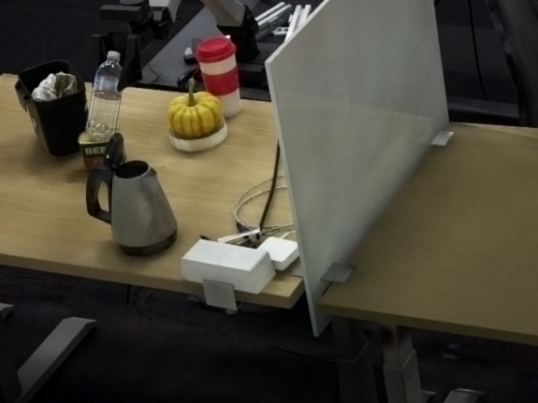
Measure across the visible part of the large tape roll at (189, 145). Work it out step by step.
Real size ≈ 13.0 cm
Edge pixels: (171, 141), (226, 130)
Size in pixels = √((226 - 171)² + (141 - 130)²) = 56 px
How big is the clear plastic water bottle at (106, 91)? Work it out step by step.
Real size ≈ 18.3 cm
Edge pixels: (98, 140), (113, 57)
Size in pixels = √((113 - 98)² + (140 - 57)²) = 84 px
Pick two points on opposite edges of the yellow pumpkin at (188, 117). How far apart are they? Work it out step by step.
Real size ≈ 12.3 cm
Edge pixels: (175, 131), (211, 94)
Size in pixels = √((211 - 175)² + (131 - 94)²) = 52 px
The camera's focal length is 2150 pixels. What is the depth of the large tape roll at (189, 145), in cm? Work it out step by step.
Depth = focal length · real size / size in pixels = 2150 · 13.0 / 56 = 499.1 cm
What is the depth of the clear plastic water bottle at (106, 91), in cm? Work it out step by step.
Depth = focal length · real size / size in pixels = 2150 · 18.3 / 84 = 468.4 cm
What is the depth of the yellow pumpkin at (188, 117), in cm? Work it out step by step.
Depth = focal length · real size / size in pixels = 2150 · 12.3 / 52 = 508.6 cm
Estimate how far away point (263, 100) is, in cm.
524.5
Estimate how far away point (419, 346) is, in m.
5.527
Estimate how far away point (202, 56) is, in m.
5.026
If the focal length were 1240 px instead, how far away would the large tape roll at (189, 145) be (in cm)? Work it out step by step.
Depth = focal length · real size / size in pixels = 1240 · 13.0 / 56 = 287.9 cm
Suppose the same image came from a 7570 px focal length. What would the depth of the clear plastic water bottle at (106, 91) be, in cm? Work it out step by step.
Depth = focal length · real size / size in pixels = 7570 · 18.3 / 84 = 1649.2 cm
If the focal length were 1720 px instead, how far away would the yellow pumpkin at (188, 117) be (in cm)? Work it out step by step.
Depth = focal length · real size / size in pixels = 1720 · 12.3 / 52 = 406.8 cm
